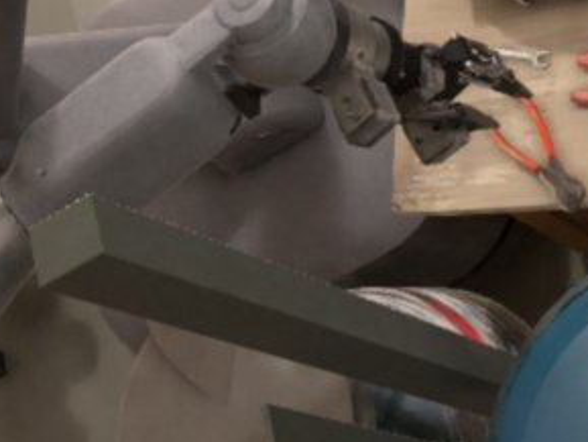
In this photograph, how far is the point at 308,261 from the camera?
5.794 feet

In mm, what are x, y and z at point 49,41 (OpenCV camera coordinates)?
(-298, -218, 1745)

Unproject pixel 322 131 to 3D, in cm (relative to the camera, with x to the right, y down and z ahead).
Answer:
(3.5, -11.1, 179.1)

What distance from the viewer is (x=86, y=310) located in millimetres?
2288

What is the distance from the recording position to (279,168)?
1.814 m

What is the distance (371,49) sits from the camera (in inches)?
45.17

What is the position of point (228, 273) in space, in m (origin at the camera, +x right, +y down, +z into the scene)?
(-0.042, 0.034, 0.929)

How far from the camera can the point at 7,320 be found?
237.9 centimetres

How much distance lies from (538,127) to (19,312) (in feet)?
3.993

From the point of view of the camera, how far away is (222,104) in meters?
1.129

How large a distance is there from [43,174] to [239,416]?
329 mm

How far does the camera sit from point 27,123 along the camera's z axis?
1683mm

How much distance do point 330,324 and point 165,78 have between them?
22.8cm

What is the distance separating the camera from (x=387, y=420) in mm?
1377

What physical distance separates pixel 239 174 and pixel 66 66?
0.267m

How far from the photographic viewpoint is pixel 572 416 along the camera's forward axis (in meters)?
1.116
